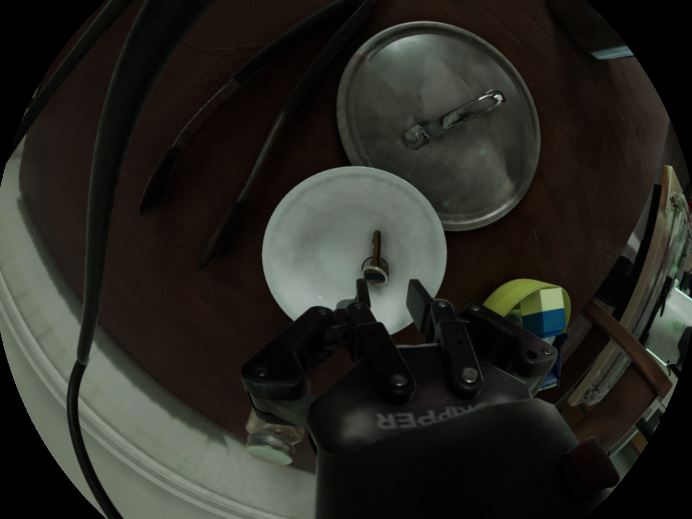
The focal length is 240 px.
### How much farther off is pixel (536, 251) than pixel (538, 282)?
27 mm

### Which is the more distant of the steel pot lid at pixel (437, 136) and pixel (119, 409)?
pixel (119, 409)

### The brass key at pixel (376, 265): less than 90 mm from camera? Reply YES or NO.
NO

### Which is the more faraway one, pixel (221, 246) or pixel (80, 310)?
pixel (80, 310)

